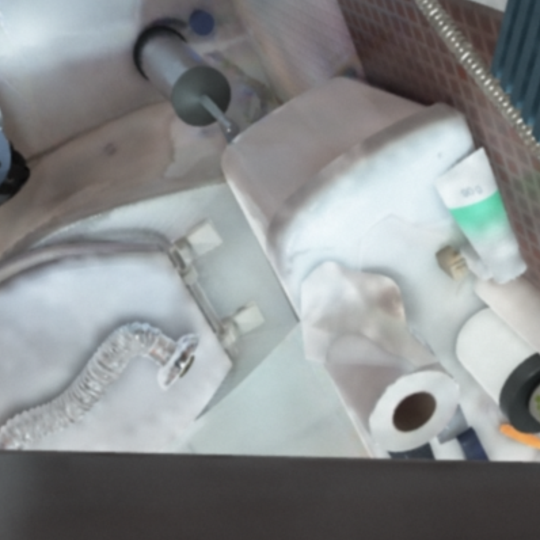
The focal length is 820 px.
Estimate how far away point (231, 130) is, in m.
1.105
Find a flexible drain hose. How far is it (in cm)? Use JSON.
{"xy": [159, 343], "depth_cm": 110.6}
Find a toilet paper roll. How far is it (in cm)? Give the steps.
Location: (367, 356)
Edges: (317, 266), (425, 443)
Size in pixels = √((425 - 317)² + (443 - 266)²) = 207 px
Actual size ≈ 19.4 cm
Depth = focal length · actual size / size in pixels = 820 · 19.4 / 207 = 76.9 cm
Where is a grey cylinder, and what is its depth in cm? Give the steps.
Location: (170, 52)
Edges: (169, 104), (210, 63)
Size in pixels = √((210 - 169)² + (104 - 63)²) = 58 px
Actual size ≈ 8.6 cm
Depth = focal length · actual size / size in pixels = 820 · 8.6 / 58 = 121.6 cm
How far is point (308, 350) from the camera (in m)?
0.825
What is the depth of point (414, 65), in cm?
81.7
